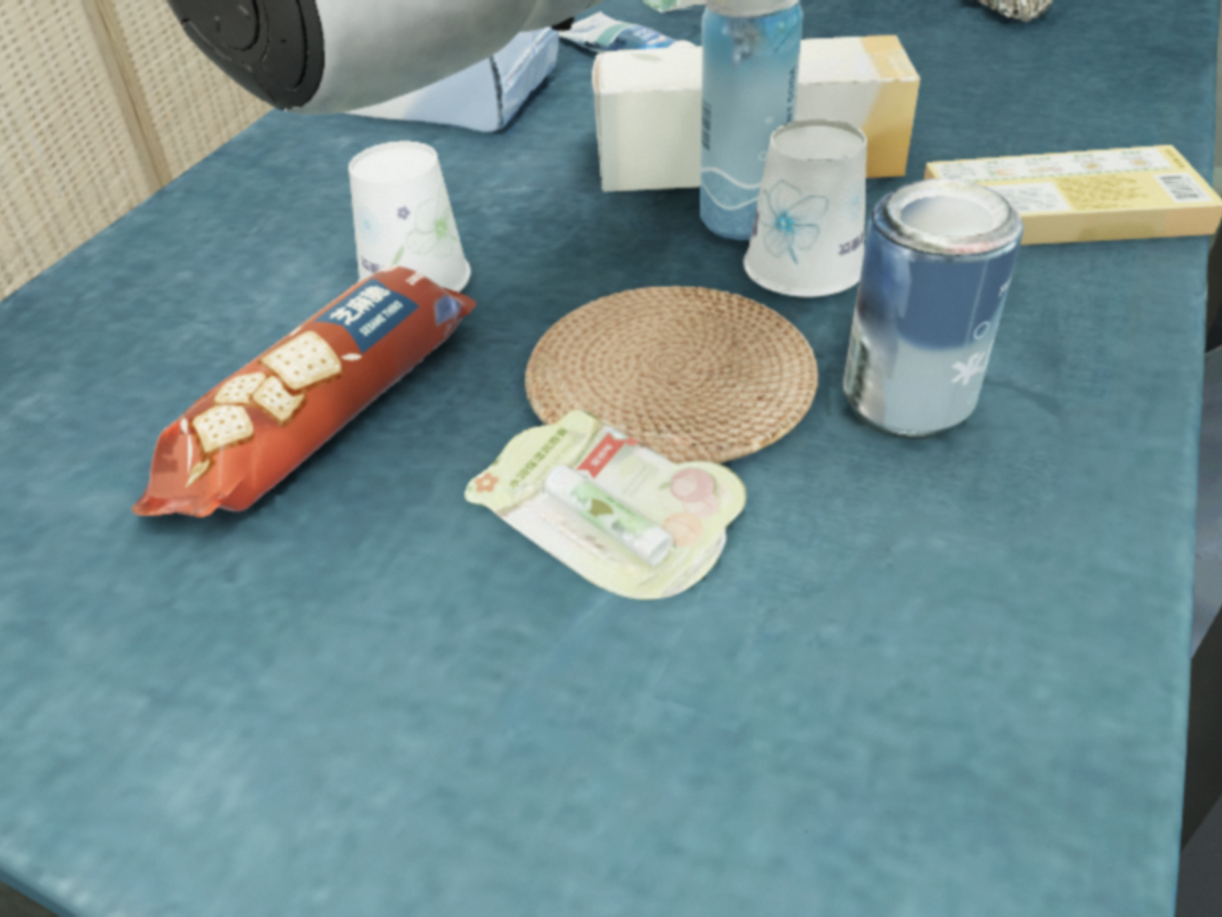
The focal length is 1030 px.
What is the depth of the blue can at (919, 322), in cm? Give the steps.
Physical size: about 12.5 cm
Edge pixels: (888, 436), (958, 180)
Size in the image = sqrt((958 - 888)^2 + (436 - 180)^2) = 265 px
Distance = focal length * physical size / size in the image = 1030 * 12.5 / 265 = 48.6 cm
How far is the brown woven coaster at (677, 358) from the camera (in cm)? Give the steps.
Physical size: about 15.6 cm
Edge pixels: (546, 331), (809, 408)
Size in the image = sqrt((809 - 546)^2 + (408 - 331)^2) = 274 px
Distance = focal length * physical size / size in the image = 1030 * 15.6 / 274 = 58.6 cm
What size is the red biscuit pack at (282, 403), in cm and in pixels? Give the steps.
Physical size: about 19.5 cm
Edge pixels: (149, 515), (431, 280)
Size in the image = sqrt((431 - 149)^2 + (515 - 280)^2) = 367 px
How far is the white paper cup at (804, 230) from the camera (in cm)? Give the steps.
Physical size: about 10.2 cm
Edge pixels: (802, 295), (809, 119)
Size in the image = sqrt((809 - 802)^2 + (295 - 119)^2) = 176 px
Distance = focal length * physical size / size in the image = 1030 * 10.2 / 176 = 59.7 cm
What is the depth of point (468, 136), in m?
0.82
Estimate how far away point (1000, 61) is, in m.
0.83
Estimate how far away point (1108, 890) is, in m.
0.35
